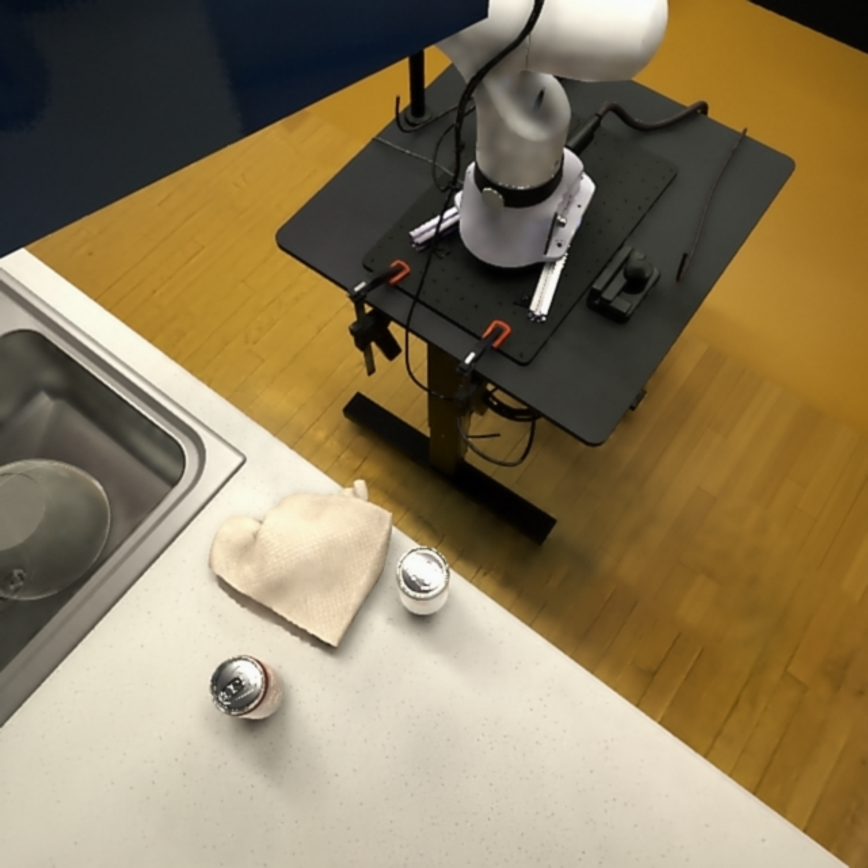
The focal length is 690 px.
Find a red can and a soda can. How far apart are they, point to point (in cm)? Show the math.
Red can: at (262, 696), depth ≈ 68.3 cm
Soda can: at (425, 571), depth ≈ 72.8 cm
Gap in the image plane ≈ 19.6 cm
Depth gap = 72.8 - 68.3 = 4.5 cm
Straight-line distance = √(gap in the image plane² + depth gap²) = √(19.6² + 4.5²) = 20.1 cm
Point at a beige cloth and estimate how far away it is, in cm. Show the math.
Position in the image: (301, 564)
Edges: (264, 513), (377, 581)
Span in the image = √((377 - 264)² + (581 - 513)²) = 132 px
Physical span ≈ 15.5 cm
Depth = focal length · physical span / span in the image = 690 · 15.5 / 132 = 81.0 cm
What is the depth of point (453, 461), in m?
1.616
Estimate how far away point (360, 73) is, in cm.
36.1
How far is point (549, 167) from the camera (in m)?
0.857
